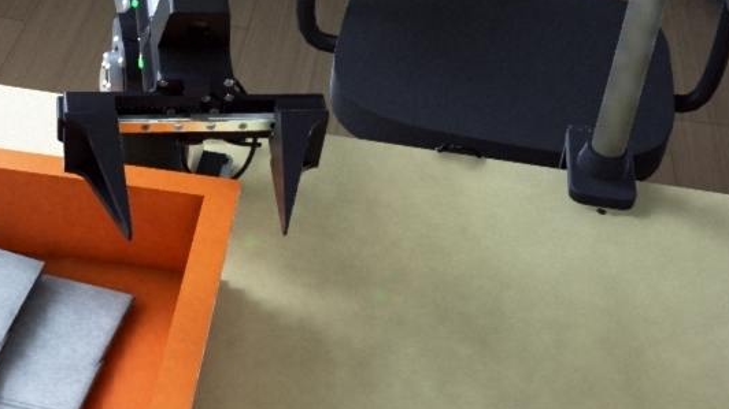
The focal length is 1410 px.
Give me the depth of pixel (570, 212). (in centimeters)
about 111.3cm
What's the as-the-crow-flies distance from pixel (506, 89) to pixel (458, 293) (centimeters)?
about 93.8cm
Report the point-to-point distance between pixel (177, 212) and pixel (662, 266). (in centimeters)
about 37.4cm
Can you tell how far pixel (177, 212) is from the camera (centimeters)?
about 96.3cm
